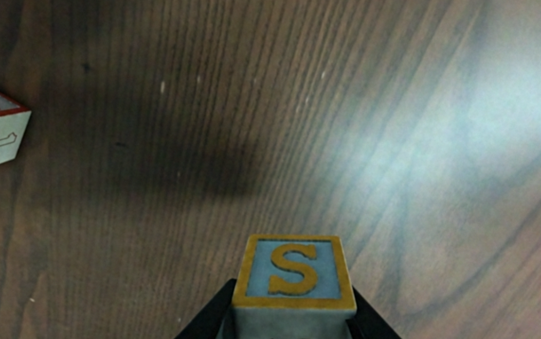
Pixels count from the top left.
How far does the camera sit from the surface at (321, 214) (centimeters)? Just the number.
15.4
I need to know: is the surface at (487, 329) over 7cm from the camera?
Yes.
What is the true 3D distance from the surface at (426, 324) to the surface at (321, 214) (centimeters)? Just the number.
10.3
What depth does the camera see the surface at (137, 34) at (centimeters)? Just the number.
13.0
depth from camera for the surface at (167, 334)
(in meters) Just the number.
0.196
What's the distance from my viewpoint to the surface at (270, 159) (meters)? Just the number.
0.145
